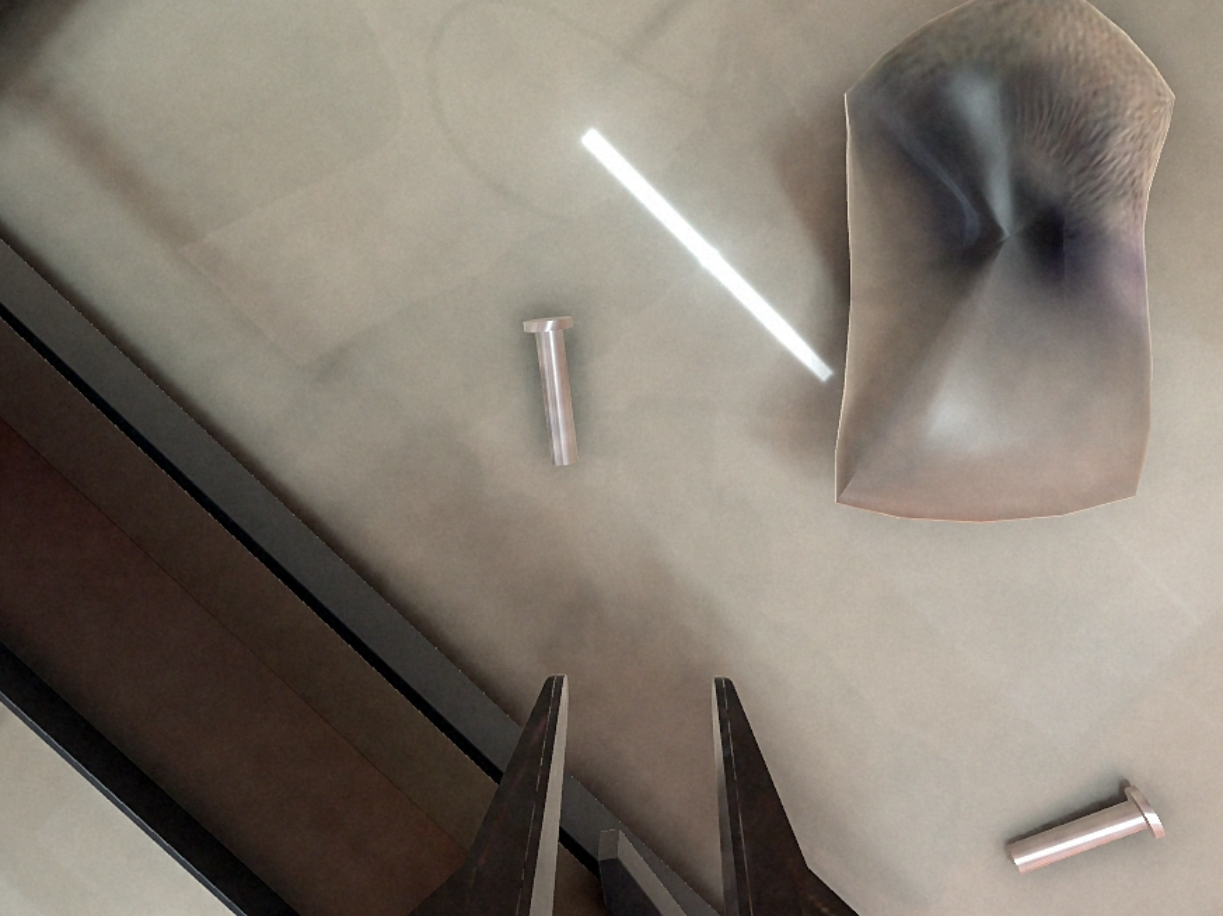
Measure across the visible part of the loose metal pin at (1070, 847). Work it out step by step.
True size: about 3.0 cm
Opposite edges: (1019, 872), (1152, 808)
Size in pixels = sqrt((1152 - 1019)^2 + (872 - 808)^2) = 148 px
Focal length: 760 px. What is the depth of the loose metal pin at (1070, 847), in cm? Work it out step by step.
Depth = focal length * true size / size in pixels = 760 * 3.0 / 148 = 15.4 cm
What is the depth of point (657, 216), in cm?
15.7
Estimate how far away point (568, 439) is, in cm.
15.6
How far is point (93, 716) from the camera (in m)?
0.117
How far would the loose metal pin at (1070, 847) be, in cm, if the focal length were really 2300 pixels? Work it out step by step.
Depth = focal length * true size / size in pixels = 2300 * 3.0 / 148 = 46.6 cm
